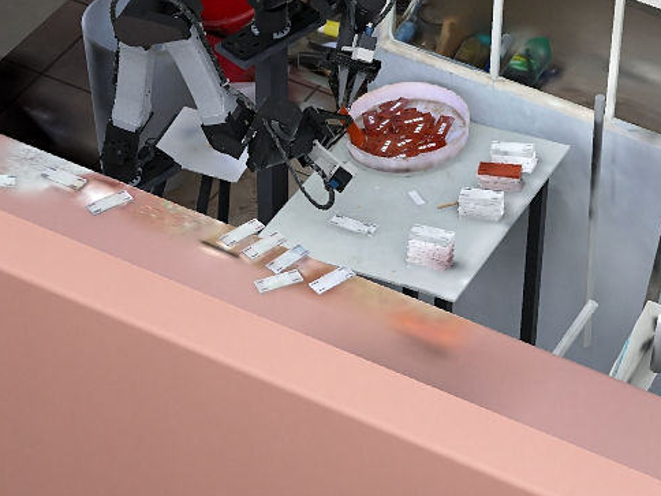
[INFO] the spot at pixel (x=172, y=138)–the white plate @ (x=340, y=276) distance (meters): 0.75
[INFO] camera-to-white plate @ (x=340, y=276) distance (meters): 4.31
[INFO] Euclidean the pink round bowl @ (x=366, y=103)–the spot at pixel (x=115, y=160) (meters): 0.53
[INFO] the pink round bowl @ (x=366, y=103) camera range (meters): 4.97
[INFO] the spot at pixel (x=271, y=282) depth (meters): 4.30
[INFO] camera-to-spot at pixel (x=115, y=160) distance (meters): 4.70
